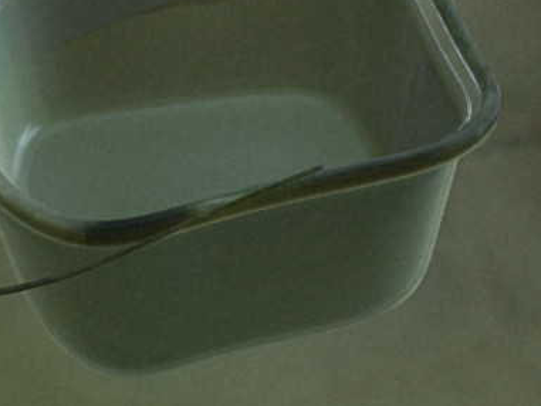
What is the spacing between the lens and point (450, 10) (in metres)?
0.374

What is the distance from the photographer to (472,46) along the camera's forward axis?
0.360 meters

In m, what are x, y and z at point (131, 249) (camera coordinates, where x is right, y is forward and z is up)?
(-0.035, 0.311, -0.012)

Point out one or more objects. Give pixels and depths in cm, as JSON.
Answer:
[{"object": "clear tub", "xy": [216, 101], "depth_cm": 44.7}]

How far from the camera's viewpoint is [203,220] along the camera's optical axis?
0.314 m

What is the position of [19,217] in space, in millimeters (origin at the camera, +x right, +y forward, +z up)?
(-64, 316, -4)

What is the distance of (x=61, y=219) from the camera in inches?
12.23

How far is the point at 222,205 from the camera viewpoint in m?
0.313

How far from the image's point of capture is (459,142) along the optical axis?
12.81 inches

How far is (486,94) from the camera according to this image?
340mm

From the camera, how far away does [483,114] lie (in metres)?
0.333
